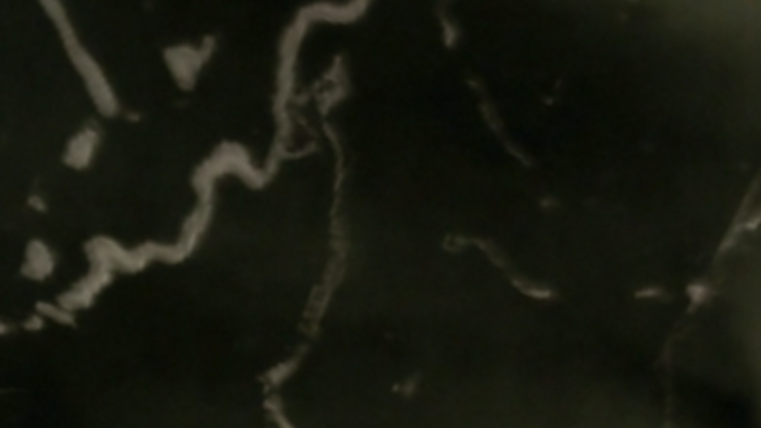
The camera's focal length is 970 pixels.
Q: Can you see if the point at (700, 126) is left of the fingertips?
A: No
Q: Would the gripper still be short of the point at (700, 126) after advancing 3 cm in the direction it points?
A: No
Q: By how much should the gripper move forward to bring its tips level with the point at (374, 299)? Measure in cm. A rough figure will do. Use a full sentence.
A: The approach-axis offset between the TCP and the point at (374, 299) is 1 cm.
